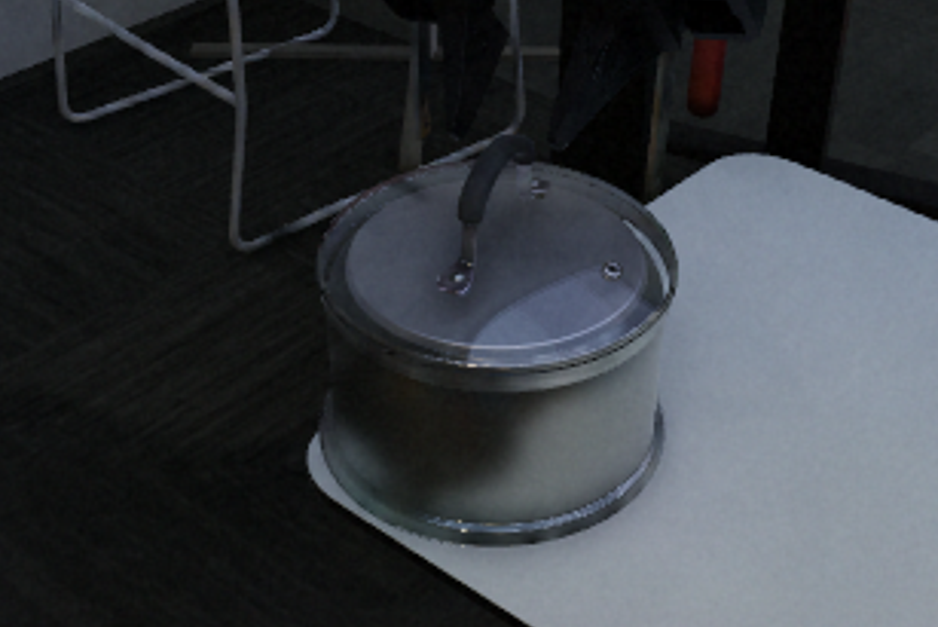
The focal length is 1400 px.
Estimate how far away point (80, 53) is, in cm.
241.6
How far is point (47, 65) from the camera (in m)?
2.375
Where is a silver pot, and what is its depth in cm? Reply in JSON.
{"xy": [597, 435], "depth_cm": 62.3}
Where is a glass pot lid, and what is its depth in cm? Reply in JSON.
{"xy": [456, 292], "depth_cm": 60.1}
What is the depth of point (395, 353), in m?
0.591
